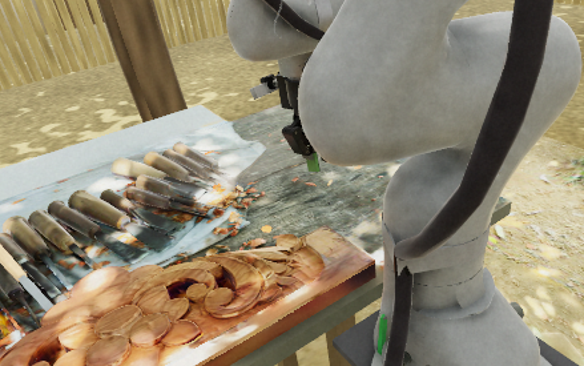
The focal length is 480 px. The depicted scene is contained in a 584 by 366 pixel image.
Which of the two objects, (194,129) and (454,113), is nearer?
(454,113)

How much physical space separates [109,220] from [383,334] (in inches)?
22.97

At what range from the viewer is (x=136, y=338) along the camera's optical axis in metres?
0.627

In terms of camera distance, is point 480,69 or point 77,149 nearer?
point 480,69

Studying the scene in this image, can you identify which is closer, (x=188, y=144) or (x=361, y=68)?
(x=361, y=68)

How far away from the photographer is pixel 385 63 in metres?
0.347

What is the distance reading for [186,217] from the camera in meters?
0.922

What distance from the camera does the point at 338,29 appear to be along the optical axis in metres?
0.371

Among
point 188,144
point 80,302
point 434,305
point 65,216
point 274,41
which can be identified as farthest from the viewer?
point 188,144

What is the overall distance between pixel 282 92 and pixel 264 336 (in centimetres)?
41.3

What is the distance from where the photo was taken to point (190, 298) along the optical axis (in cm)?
67.8

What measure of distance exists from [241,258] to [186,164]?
1.233 feet

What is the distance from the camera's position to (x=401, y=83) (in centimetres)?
35.2

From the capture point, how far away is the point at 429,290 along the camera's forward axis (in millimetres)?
483

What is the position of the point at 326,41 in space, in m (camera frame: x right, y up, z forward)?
(0.028, 0.112, 0.381)

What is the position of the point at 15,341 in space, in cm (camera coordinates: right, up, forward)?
(-37.8, -21.8, 67.5)

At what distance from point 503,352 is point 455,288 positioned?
0.083 metres

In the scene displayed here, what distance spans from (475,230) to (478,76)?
15.4cm

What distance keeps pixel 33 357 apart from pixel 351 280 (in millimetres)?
430

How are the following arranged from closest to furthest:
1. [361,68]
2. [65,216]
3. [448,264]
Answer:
1. [361,68]
2. [448,264]
3. [65,216]

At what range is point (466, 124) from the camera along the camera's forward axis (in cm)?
38.6

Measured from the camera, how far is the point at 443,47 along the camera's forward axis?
35.7 centimetres

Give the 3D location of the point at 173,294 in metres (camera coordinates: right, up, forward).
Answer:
(-0.178, -0.170, 0.732)
